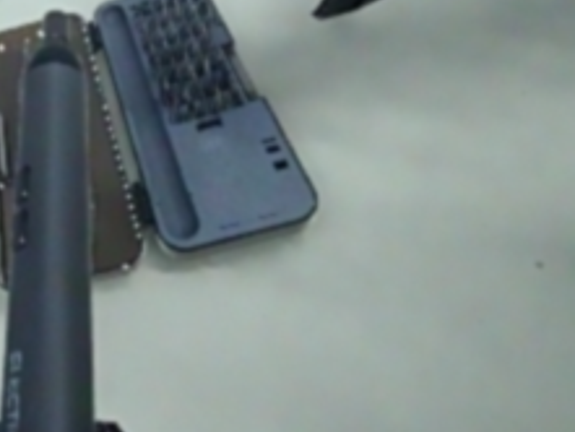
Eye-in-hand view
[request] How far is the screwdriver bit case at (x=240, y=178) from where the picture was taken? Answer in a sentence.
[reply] Measured from the camera, the screwdriver bit case at (x=240, y=178) is 28.1 cm away.
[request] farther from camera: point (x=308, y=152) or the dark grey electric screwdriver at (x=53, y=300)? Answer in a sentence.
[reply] Comparing the dark grey electric screwdriver at (x=53, y=300) and point (x=308, y=152), the more distant object is point (x=308, y=152).
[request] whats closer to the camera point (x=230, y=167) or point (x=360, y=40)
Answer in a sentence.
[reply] Comparing how far point (x=230, y=167) and point (x=360, y=40) are from the camera, the nearer is point (x=230, y=167).
